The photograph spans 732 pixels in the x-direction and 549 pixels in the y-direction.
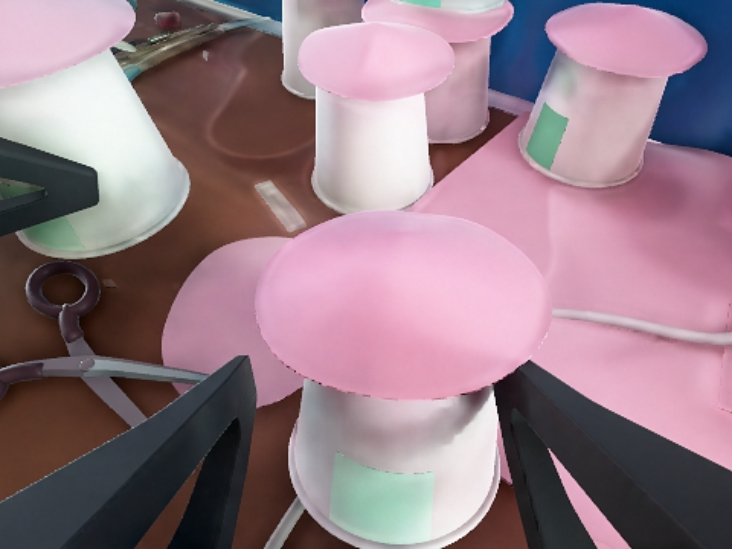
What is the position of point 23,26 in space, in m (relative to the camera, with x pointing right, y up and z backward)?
(-0.101, 0.073, -0.142)

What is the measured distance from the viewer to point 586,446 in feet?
0.22

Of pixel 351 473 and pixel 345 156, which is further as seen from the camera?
pixel 345 156

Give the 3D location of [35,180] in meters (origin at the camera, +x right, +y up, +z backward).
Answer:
(-0.107, 0.030, -0.157)

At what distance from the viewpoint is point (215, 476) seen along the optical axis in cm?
9.8

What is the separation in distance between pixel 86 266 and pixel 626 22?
0.925ft

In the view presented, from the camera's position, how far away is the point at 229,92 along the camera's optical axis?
0.34 metres

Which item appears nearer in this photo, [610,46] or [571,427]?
[571,427]

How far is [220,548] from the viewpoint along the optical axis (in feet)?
0.30

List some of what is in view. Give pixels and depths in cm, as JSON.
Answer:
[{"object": "pink topped white cup", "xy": [362, 345], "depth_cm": 9.7}, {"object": "dark handled scissors", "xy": [95, 365], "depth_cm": 19.5}, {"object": "cup house", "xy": [391, 174], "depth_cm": 23.8}, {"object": "white cable", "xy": [624, 324], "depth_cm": 19.4}]

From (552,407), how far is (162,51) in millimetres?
402

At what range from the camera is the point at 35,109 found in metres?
0.15

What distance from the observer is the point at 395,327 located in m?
0.10

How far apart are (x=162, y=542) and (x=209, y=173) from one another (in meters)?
0.20

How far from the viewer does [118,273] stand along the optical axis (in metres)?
0.23

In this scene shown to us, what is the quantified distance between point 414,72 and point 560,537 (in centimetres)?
17.8

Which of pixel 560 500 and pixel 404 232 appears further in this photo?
pixel 404 232

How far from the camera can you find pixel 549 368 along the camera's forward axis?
0.612ft
